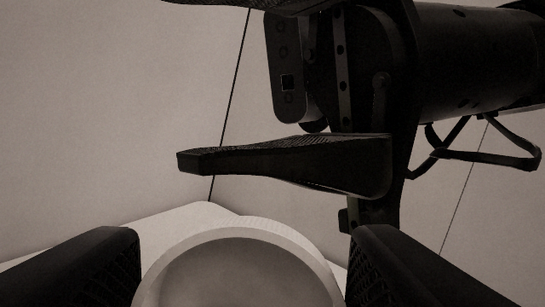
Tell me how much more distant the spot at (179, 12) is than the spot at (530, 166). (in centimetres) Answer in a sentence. Relative to the spot at (530, 166), the spot at (179, 12) is further back by 43.5 cm.
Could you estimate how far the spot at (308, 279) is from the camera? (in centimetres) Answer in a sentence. By my estimate, the spot at (308, 279) is 7.5 cm from the camera.
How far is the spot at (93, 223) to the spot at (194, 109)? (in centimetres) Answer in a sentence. The real-world distance between the spot at (93, 223) and the spot at (194, 109) is approximately 22.5 cm.
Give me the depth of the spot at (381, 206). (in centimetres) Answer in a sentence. By my estimate, the spot at (381, 206) is 20.4 cm from the camera.
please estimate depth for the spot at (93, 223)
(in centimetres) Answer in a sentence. The camera sees the spot at (93, 223) at a depth of 64.1 cm.
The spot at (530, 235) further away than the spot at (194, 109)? No.
